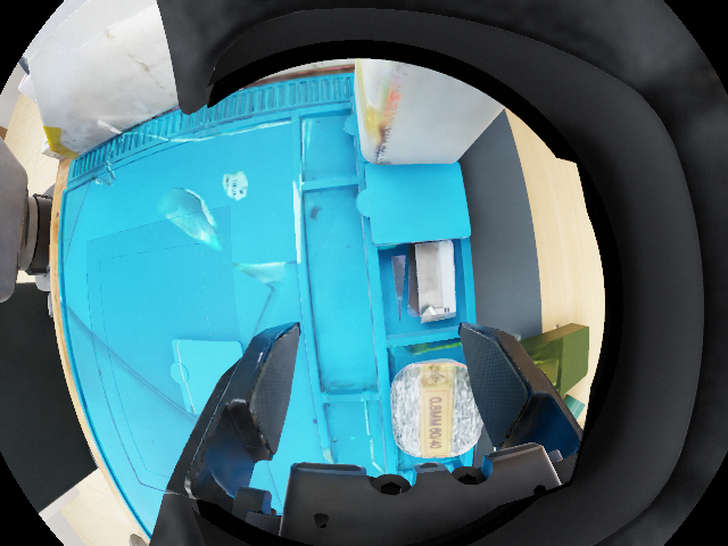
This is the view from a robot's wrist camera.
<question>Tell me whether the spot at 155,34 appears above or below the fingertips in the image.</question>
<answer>Above</answer>
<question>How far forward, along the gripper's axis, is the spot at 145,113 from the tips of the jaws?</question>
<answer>Approximately 2.5 inches</answer>
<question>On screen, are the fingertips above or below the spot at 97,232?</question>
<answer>Below</answer>
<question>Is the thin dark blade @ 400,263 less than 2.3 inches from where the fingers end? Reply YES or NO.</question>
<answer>YES</answer>
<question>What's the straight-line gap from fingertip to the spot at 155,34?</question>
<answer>Approximately 6.8 inches</answer>
